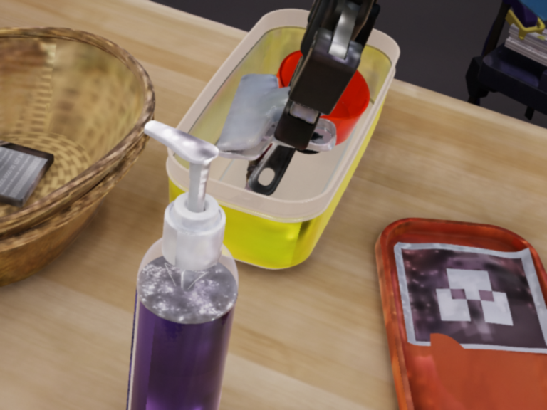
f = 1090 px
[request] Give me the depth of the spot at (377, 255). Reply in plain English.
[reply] 736 millimeters.
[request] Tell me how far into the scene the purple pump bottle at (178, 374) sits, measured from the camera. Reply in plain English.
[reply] Its depth is about 510 millimeters.
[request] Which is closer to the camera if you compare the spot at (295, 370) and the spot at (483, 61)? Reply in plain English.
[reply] That would be the spot at (295, 370).
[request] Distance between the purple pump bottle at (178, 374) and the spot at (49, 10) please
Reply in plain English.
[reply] That's roughly 523 millimeters.
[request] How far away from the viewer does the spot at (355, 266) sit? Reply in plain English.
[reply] Looks like 735 millimeters.
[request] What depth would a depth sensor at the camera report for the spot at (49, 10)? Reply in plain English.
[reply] The camera is 944 millimeters from the spot at (49, 10).
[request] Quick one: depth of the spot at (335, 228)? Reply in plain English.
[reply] Depth: 764 millimeters.
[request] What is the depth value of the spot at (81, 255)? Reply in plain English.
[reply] The spot at (81, 255) sits about 708 millimeters away.
